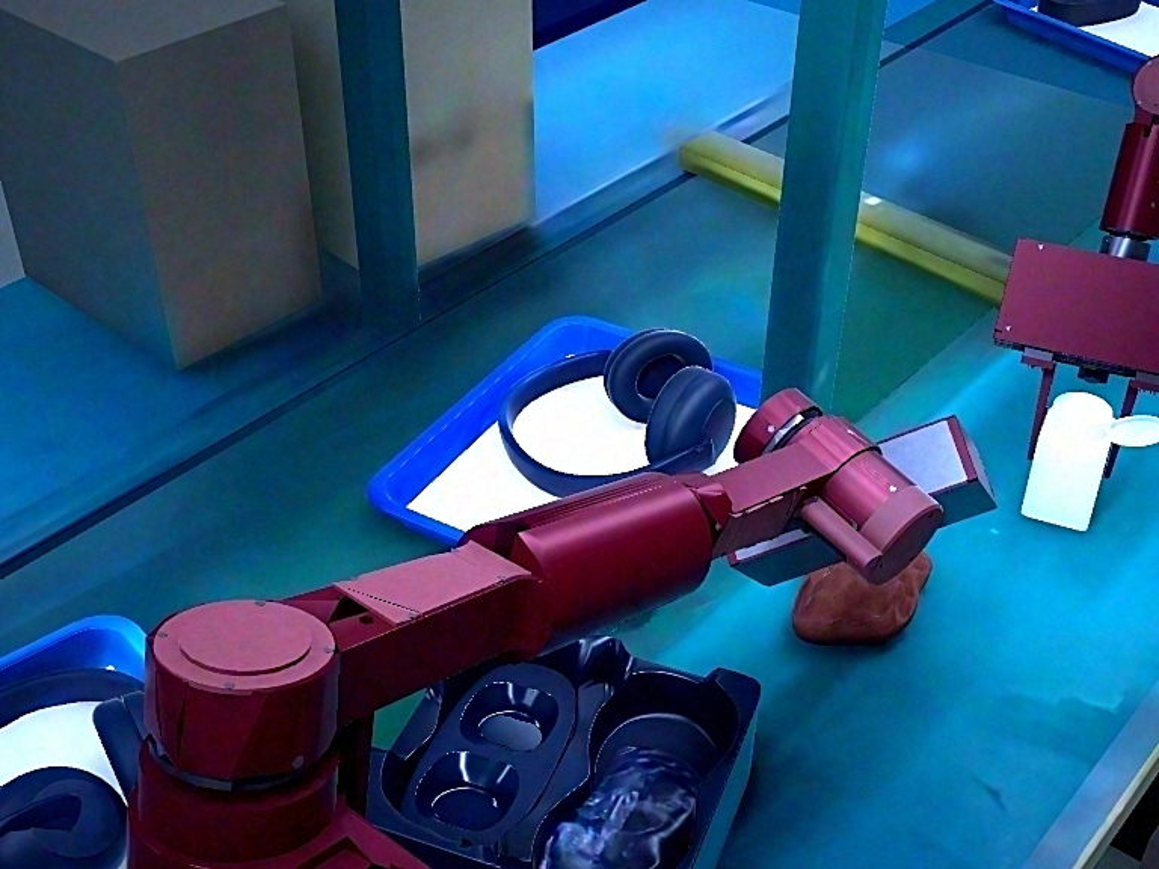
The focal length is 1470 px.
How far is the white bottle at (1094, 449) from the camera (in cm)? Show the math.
True span ≈ 10.6 cm
Endpoints: (1067, 527), (1110, 405)
Apparent span = √((1110 − 1067)² + (527 − 405)²) = 129 px
Distance = focal length × true span ÷ apparent span = 1470 × 10.6 ÷ 129 = 120.8 cm
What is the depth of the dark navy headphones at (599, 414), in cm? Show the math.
True span ≈ 19.8 cm
Endpoints: (499, 433), (733, 389)
Apparent span = √((733 − 499)² + (433 − 389)²) = 238 px
Distance = focal length × true span ÷ apparent span = 1470 × 19.8 ÷ 238 = 122.3 cm
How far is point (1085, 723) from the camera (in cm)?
101.5
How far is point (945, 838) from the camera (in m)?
0.938
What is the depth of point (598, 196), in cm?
164.3
